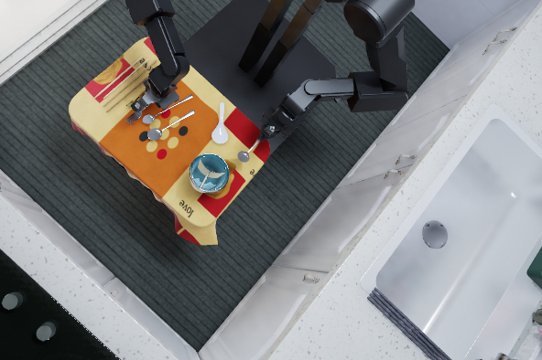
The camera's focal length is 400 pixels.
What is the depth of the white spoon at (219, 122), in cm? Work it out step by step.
Actual size ≈ 14.3 cm
Edge pixels: (219, 103), (219, 143)
Size in the image = 143 − 103 = 40 px
Distance = focal length × actual size ÷ size in the image = 400 × 14.3 ÷ 40 = 143.0 cm
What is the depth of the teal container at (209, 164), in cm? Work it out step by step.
Actual size ≈ 12.5 cm
Edge pixels: (189, 173), (229, 173)
Size in the image = 229 − 189 = 40 px
Distance = focal length × actual size ÷ size in the image = 400 × 12.5 ÷ 40 = 125.0 cm
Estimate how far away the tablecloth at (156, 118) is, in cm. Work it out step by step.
Actual size ≈ 61.5 cm
Edge pixels: (106, 68), (235, 197)
Size in the image = √((235 − 106)² + (197 − 68)²) = 182 px
Distance = focal length × actual size ÷ size in the image = 400 × 61.5 ÷ 182 = 135.2 cm
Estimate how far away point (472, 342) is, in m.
1.167
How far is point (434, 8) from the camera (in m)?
2.214
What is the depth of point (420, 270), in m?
1.378
